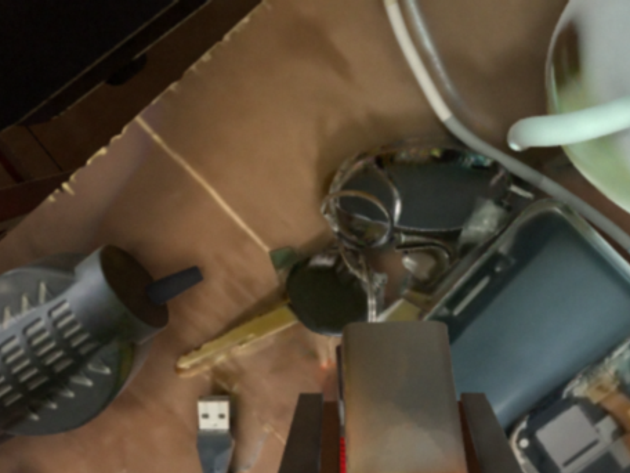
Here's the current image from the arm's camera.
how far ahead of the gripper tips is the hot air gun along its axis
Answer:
9.7cm ahead.
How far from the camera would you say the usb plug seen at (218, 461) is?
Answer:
It's about 27.2cm away.
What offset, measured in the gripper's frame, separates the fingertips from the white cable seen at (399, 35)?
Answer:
About 0.9cm right, 6.4cm up and 13.5cm forward.
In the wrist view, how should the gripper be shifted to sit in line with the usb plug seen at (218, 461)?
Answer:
The offset is 5.8cm left and 9.1cm down.
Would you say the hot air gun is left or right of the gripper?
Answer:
I'd say left.
